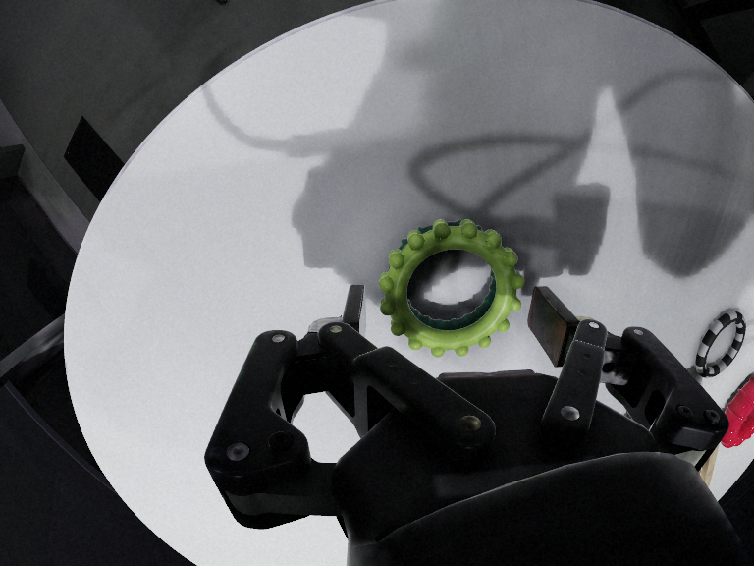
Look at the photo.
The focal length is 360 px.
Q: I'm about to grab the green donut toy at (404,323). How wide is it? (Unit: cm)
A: 6.4 cm
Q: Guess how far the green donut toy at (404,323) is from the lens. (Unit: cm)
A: 16.3 cm
